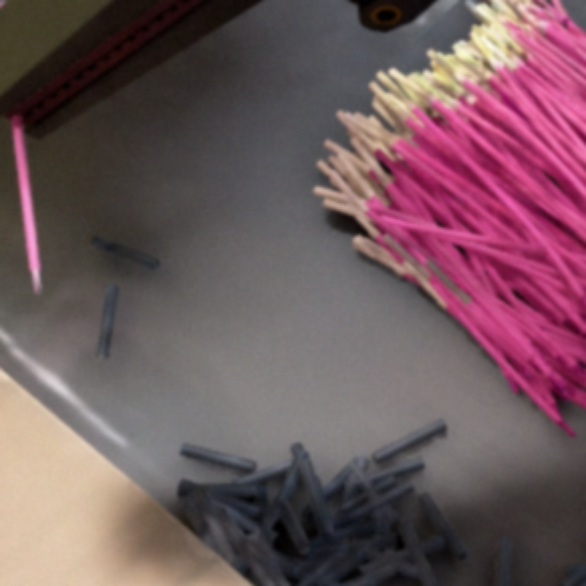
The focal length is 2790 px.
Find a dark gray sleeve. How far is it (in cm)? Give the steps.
Position in the image: (403, 446)
Edges: (373, 458), (444, 423)
Size in the image = sqrt((444 - 373)^2 + (458 - 423)^2) = 79 px
True size: about 2.0 cm
Distance from the camera = focal length * true size / size in the image = 2790 * 2.0 / 79 = 70.6 cm
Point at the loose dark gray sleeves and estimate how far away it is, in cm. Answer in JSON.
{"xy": [218, 502], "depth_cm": 68.6}
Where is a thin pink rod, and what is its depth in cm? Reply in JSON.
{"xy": [17, 129], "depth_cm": 57.1}
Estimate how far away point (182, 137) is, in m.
0.760
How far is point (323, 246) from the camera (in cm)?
73.7
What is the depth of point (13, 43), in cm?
56.7
